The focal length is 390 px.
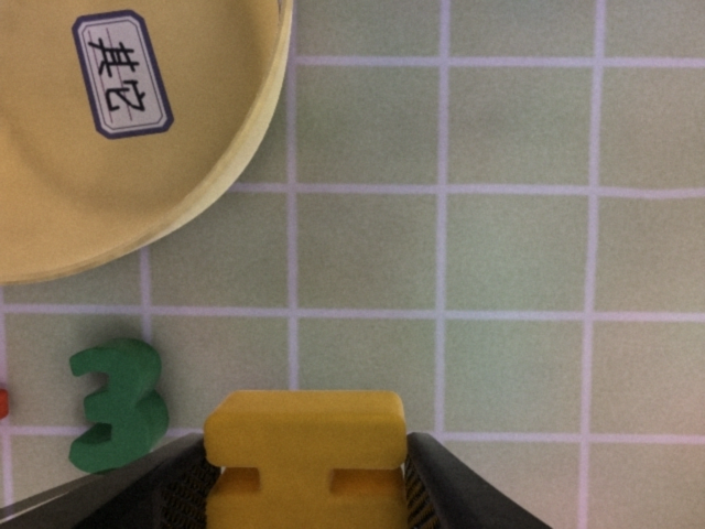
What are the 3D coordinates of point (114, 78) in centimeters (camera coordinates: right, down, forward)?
(-7.2, -5.6, 11.7)

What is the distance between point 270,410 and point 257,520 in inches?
0.72

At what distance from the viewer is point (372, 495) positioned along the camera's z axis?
6.3 centimetres

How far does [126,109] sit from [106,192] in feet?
0.085

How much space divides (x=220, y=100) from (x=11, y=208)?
6.5 cm

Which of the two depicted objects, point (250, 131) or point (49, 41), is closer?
point (250, 131)

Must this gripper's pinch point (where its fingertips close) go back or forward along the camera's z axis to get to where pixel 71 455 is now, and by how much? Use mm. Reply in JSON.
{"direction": "forward", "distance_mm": 39}

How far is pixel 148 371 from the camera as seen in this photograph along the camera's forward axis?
115 mm

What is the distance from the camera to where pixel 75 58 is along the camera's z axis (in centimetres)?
11.7

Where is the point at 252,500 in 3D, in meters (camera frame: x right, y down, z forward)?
(-0.016, 0.039, 0.064)

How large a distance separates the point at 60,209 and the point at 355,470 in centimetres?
11.0

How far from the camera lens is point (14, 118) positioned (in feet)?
0.389

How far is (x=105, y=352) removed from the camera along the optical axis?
111 millimetres

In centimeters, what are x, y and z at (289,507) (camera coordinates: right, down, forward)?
(-1.0, 4.0, 6.4)

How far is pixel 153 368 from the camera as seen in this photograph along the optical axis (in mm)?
118

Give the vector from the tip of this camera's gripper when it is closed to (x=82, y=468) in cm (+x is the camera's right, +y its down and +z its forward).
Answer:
(-7.1, 1.9, 3.9)

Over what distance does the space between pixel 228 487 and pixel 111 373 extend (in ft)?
0.220

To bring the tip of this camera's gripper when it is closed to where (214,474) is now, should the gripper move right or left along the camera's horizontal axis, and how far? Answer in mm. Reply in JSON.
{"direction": "left", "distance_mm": 17}

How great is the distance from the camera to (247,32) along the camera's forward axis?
11.7 centimetres

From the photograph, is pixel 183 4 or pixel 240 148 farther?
pixel 183 4

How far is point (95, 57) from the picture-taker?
117 mm

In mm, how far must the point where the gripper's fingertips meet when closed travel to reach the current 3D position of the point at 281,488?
11

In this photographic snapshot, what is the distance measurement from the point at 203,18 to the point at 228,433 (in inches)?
4.62

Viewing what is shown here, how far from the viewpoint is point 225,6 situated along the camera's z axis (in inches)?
4.58
